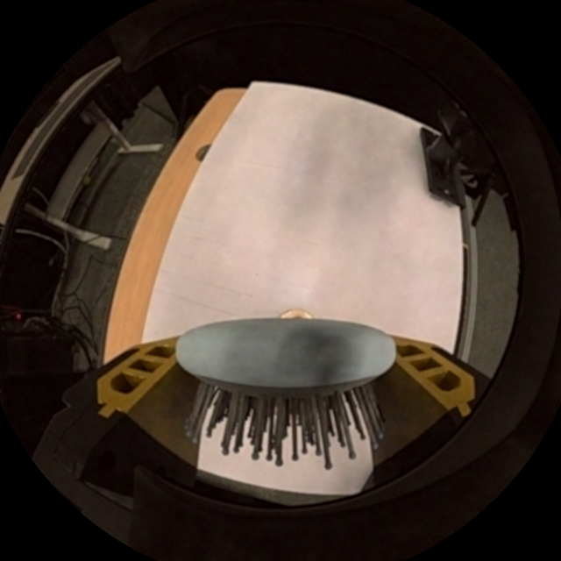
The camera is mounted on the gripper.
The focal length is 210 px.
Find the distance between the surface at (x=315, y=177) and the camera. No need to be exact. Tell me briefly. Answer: Somewhere near 30 centimetres.
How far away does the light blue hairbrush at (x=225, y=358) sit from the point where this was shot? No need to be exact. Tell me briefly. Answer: It's about 4 centimetres away.
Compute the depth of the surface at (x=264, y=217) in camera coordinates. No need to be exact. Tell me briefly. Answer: The surface at (x=264, y=217) sits about 29 centimetres away.
